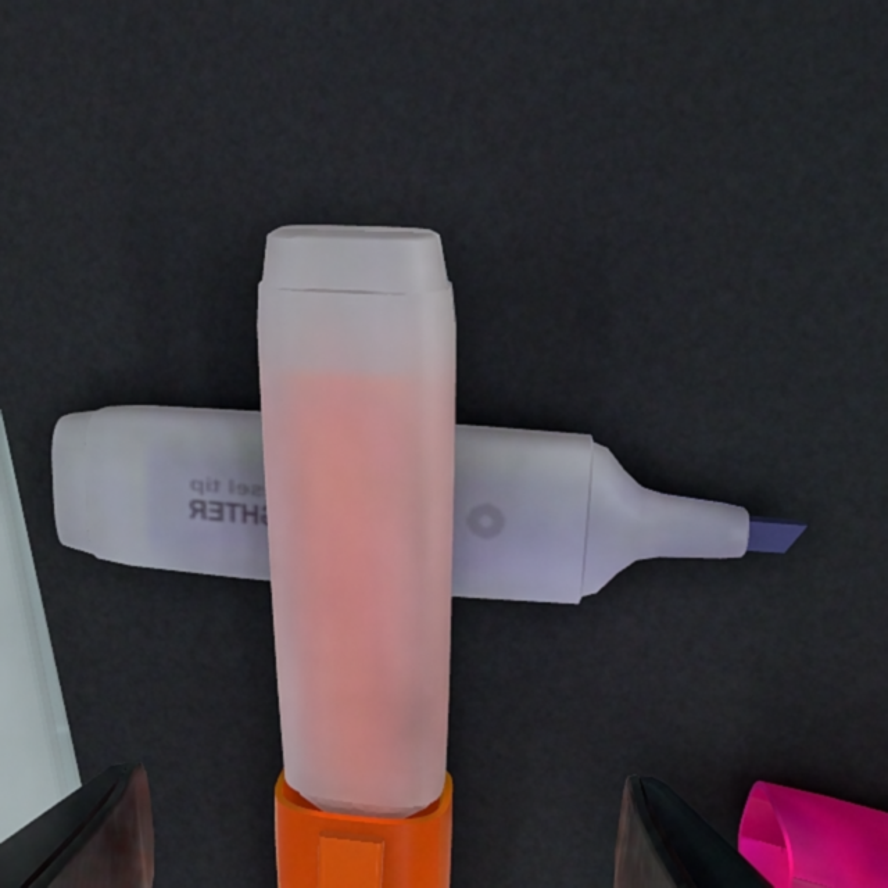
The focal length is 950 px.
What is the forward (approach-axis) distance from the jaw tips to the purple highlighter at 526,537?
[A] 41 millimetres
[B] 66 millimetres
[A] 41 millimetres
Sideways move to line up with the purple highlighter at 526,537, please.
right: 18 millimetres
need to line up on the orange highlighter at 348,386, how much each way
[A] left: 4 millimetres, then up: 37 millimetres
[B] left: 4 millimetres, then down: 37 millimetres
[A] left: 4 millimetres, then up: 37 millimetres
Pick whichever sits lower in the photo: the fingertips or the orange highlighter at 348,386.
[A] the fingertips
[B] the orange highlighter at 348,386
[A] the fingertips
